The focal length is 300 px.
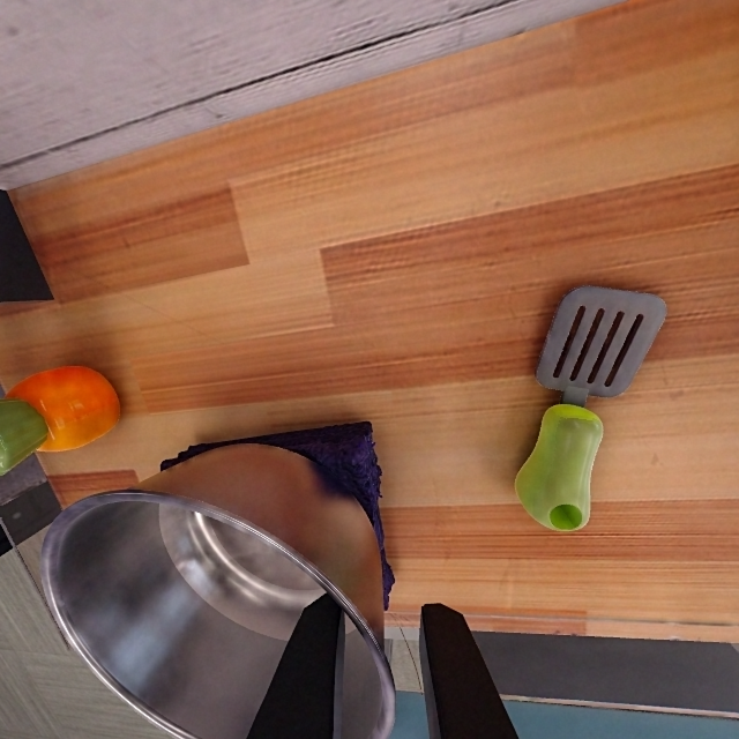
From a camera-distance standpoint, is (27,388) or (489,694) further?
(27,388)

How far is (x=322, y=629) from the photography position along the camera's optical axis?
0.270 ft

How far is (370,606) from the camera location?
82 mm

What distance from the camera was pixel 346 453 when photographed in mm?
107

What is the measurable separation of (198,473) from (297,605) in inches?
4.01

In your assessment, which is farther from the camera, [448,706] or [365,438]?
[365,438]

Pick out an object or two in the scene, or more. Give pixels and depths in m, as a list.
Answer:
- spatula [539,487]: 0.108 m

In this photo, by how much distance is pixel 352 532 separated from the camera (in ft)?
0.31

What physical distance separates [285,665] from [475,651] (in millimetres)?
49

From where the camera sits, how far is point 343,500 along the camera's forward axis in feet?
0.34

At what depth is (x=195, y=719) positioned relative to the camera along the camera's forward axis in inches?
4.46

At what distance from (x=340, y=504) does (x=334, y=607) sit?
2.8 cm

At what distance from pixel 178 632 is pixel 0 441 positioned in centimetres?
10.4

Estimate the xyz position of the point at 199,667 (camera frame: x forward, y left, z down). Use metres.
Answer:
(0.124, 0.071, 0.125)

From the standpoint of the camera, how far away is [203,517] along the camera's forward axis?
14.2cm

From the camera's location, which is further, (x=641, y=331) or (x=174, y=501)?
(x=641, y=331)

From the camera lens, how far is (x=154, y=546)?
12.8 cm

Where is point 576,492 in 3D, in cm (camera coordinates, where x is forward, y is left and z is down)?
(10.3, -7.2, 4.3)
